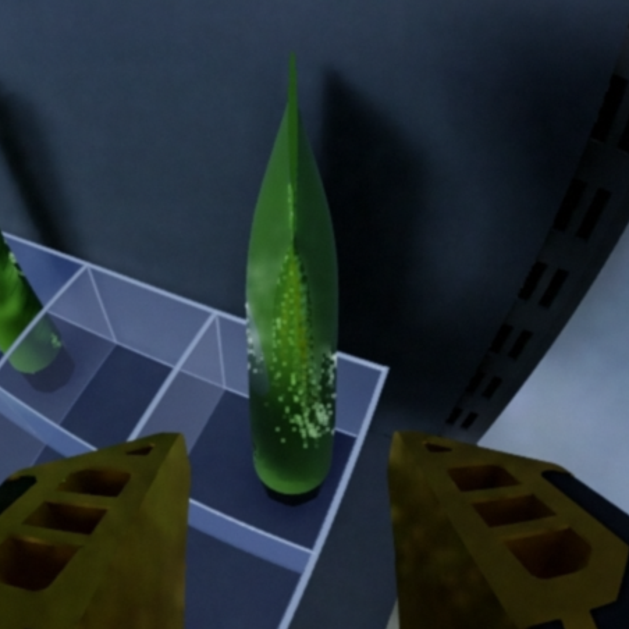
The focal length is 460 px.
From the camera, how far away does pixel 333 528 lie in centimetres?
16.3

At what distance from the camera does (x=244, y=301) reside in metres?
0.155

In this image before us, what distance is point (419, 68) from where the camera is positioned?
78 millimetres

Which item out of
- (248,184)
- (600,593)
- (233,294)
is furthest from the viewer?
(233,294)

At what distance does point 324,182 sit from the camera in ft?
0.351

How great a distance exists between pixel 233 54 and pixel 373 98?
33 millimetres

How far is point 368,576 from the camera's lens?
0.496 ft

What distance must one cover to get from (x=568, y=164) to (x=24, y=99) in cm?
15.7

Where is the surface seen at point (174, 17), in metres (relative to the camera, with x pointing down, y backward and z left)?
(-0.067, -0.084, 0.031)

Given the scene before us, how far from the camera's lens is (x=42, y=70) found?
106mm

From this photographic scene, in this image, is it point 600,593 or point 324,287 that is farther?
point 324,287

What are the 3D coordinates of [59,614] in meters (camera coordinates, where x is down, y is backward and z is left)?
(0.030, -0.033, 0.025)

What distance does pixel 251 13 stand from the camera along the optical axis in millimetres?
79

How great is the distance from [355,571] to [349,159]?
0.142 meters

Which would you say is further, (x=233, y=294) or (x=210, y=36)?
(x=233, y=294)

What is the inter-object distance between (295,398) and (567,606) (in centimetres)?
5.9

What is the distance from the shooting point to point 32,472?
6.3 centimetres
